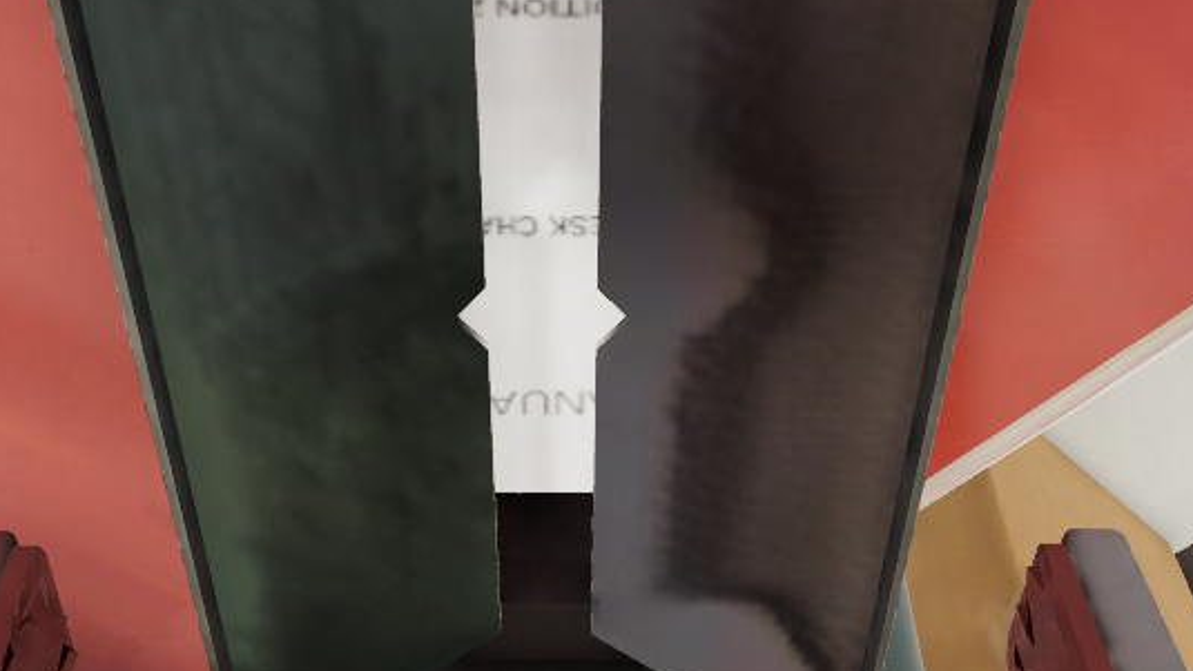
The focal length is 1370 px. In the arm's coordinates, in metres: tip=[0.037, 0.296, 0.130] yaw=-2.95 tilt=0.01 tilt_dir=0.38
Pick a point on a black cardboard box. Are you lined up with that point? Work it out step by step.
Black cardboard box: at (799, 277)
Where the gripper would land: (549, 171)
Offset right in the image ≈ 0.030 m
Offset up in the image ≈ -0.001 m
Image right, in the arm's axes = (cos(yaw), sin(yaw)) = (cos(-2.95), sin(-2.95)) = (-0.982, -0.190)
Image up, in the arm's axes = (-sin(yaw), cos(yaw)) = (0.190, -0.982)
Move = offset right × image right + offset up × image up = 0.030 × (-0.982, -0.190) + (-0.001) × (0.190, -0.982) = (-0.030, -0.005) m
New position = tip + move = (0.037, 0.296) + (-0.030, -0.005) = (0.007, 0.291) m
Length of the move = √((-0.030)² + (-0.005)²) = 0.030 m
Lined up (within 0.02 m)? 0.030 ≥ 0.02, so no
